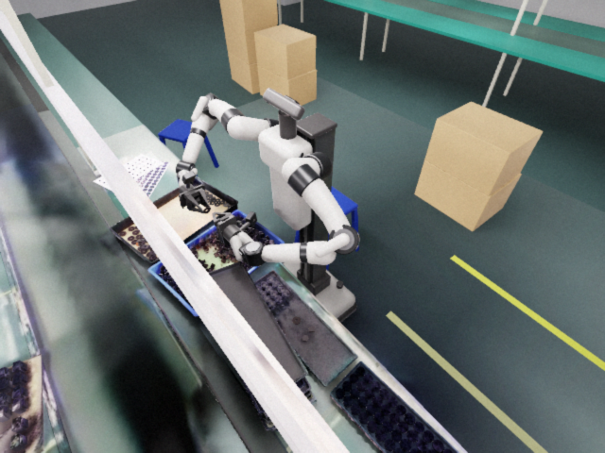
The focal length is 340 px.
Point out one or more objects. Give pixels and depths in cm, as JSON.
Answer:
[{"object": "white perforated sheet", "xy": [148, 164], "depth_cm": 188.3}, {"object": "black tray", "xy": [442, 440], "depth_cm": 94.4}, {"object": "blue bin", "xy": [209, 254], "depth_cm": 144.0}, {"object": "dark grey tray", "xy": [317, 354], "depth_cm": 112.6}]

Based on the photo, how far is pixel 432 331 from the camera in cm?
198.5

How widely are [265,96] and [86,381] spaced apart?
3.553 feet

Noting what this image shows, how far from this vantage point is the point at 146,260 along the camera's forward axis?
1362 mm

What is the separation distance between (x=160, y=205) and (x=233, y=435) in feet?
3.52

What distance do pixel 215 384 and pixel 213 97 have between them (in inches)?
41.76

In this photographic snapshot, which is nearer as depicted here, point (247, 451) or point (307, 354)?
point (247, 451)

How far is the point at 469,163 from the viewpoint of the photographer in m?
2.29

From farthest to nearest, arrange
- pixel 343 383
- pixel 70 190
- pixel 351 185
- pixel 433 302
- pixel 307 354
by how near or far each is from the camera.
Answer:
pixel 351 185 > pixel 433 302 > pixel 70 190 > pixel 307 354 > pixel 343 383

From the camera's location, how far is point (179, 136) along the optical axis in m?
2.66

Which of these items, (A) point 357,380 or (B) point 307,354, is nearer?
(A) point 357,380

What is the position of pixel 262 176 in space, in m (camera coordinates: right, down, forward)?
(-0.351, -0.433, 2.996)

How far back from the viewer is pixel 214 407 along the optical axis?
1.04m

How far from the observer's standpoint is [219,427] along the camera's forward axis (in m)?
1.00

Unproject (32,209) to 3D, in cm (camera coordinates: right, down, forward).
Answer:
(-130.1, -8.4, 165.3)

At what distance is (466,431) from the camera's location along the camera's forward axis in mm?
1632

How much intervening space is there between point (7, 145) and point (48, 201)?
0.71 m

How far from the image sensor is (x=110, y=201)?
1.68 m
